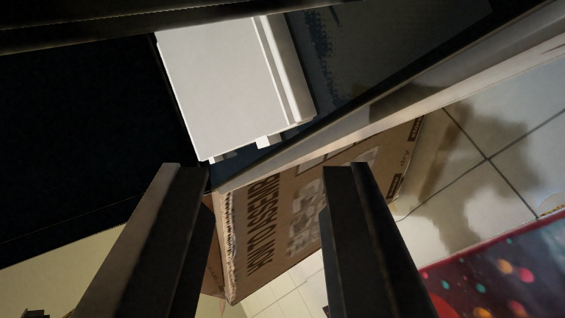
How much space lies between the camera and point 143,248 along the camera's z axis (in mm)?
67

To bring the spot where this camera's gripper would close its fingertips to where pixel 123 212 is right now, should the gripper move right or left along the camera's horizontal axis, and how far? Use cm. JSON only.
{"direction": "left", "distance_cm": 12.5}

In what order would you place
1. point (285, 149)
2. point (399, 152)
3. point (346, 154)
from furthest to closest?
point (399, 152) > point (346, 154) > point (285, 149)

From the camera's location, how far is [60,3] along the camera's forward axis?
18mm

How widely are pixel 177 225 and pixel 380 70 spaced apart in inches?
2.63

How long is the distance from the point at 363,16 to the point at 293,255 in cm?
62.1

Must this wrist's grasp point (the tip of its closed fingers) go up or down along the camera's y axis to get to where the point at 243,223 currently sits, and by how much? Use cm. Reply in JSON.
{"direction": "down", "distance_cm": 8.5}

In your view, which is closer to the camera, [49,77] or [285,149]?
[285,149]

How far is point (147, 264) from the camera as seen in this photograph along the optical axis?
0.213 feet

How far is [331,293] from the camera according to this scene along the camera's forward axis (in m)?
0.078

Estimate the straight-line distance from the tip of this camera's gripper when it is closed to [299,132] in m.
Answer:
0.054

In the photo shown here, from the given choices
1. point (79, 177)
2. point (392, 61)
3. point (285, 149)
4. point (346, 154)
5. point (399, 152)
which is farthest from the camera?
point (399, 152)

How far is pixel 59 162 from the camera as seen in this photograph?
0.273 m

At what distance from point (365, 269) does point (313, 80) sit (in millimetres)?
77

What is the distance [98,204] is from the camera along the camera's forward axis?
0.911 ft

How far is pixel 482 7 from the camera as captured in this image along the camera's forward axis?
2.67 inches

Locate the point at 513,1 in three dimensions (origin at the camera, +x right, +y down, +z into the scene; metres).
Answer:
(0.043, -0.029, 0.063)

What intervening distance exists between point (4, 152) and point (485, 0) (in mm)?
318

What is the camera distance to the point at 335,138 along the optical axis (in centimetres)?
13.9

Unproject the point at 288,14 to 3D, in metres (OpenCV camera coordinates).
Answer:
(0.002, -0.052, 0.123)

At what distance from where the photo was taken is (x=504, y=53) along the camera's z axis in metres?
0.075

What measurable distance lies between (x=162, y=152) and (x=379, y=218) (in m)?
0.267

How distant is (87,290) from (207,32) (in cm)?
14.1

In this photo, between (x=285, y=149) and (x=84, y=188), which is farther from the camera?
(x=84, y=188)

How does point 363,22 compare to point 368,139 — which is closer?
point 363,22

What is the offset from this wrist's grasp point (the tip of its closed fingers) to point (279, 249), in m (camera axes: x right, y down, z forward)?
(-0.001, 0.153, 0.525)

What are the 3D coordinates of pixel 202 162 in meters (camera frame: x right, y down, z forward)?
(-0.070, 0.003, 0.301)
